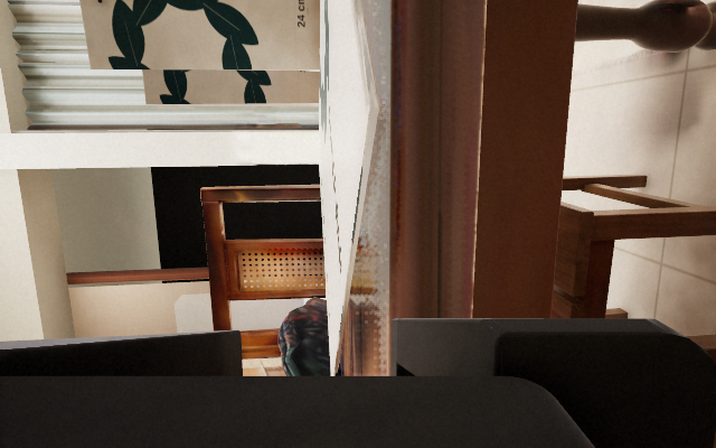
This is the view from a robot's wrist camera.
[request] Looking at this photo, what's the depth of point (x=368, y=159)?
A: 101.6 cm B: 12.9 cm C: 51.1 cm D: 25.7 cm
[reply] B
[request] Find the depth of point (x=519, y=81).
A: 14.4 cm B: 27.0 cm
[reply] B
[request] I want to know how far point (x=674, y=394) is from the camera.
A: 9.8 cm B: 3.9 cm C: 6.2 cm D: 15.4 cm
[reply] B
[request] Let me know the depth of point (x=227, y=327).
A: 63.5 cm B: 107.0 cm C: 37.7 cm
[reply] B
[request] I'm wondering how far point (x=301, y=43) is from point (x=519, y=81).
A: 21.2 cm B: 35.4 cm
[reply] B
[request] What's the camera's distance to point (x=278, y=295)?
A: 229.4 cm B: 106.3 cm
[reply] B
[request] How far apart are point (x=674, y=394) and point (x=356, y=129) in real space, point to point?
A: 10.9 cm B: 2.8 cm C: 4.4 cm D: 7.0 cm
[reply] A
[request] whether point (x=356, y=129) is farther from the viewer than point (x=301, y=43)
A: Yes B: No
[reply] B
